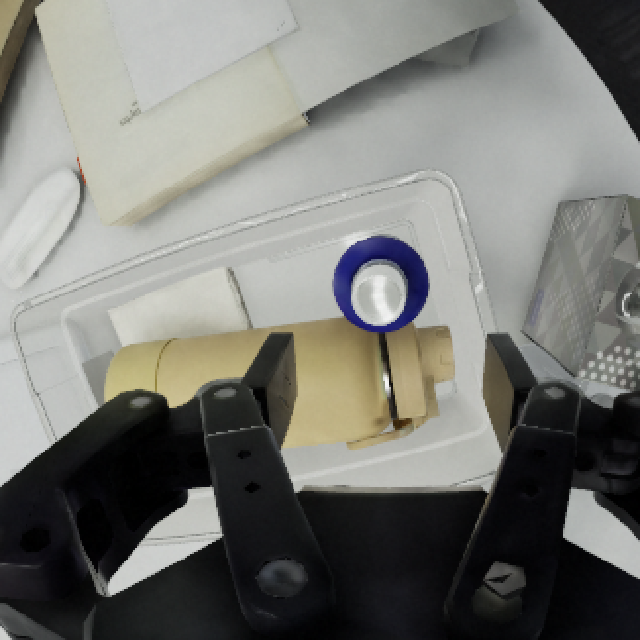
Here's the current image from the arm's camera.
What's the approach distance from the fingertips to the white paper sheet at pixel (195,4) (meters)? 0.238 m.
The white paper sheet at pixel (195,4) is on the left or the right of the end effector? Left.
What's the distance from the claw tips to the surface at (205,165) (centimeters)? 26.2 cm.
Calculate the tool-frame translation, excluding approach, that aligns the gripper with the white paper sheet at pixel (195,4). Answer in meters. 0.152 m left, then 0.184 m up.
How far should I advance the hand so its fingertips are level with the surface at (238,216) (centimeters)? 25.1 cm.
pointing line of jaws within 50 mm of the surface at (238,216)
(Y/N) N.
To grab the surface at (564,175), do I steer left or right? Right.
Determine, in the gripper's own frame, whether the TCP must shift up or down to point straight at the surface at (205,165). Up.
